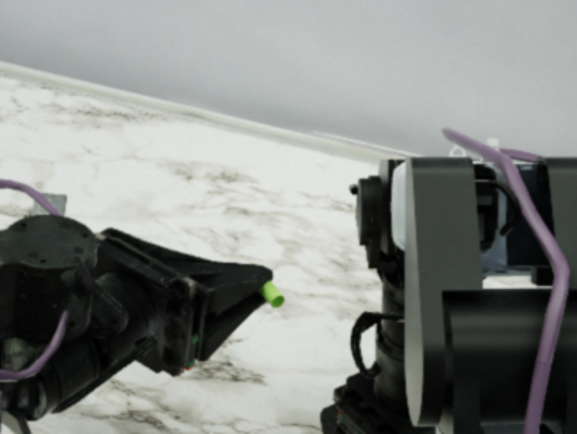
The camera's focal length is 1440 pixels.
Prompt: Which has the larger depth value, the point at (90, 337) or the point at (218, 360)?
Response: point at (218, 360)

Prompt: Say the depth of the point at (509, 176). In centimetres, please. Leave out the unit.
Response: 67.1

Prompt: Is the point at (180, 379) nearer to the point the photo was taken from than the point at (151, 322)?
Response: no

